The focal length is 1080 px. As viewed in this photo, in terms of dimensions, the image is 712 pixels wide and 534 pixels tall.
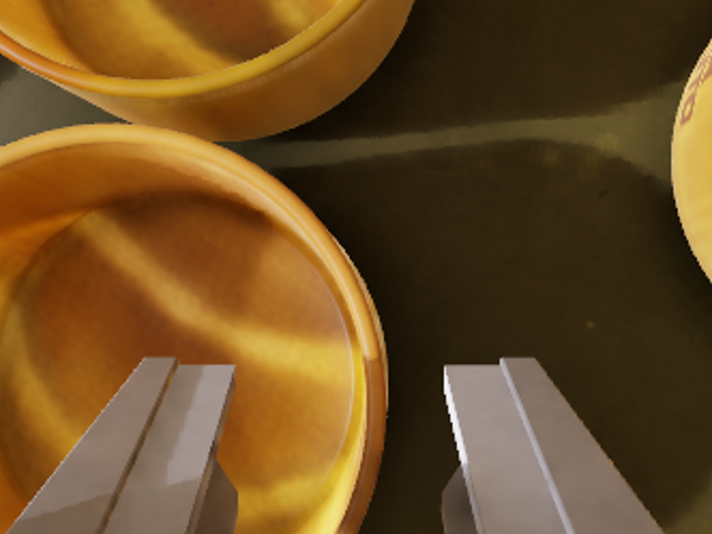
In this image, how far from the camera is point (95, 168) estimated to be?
0.18 meters

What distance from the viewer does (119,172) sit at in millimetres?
184

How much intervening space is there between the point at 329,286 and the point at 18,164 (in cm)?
6.4

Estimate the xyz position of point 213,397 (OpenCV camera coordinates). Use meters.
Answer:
(-0.017, 0.016, 0.133)

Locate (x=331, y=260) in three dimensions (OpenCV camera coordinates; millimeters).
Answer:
(-4, -1, 156)

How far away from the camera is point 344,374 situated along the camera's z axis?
0.20 meters

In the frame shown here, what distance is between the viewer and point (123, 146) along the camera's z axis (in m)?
0.16

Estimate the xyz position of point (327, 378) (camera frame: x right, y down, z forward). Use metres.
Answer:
(-0.005, 0.021, 0.203)

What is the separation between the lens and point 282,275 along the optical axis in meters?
0.20

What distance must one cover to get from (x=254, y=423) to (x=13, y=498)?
46 mm

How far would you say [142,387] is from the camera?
0.438 ft

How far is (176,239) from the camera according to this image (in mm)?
206

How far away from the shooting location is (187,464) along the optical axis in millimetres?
115

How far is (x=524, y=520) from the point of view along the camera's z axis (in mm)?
103

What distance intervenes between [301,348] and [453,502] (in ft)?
0.22
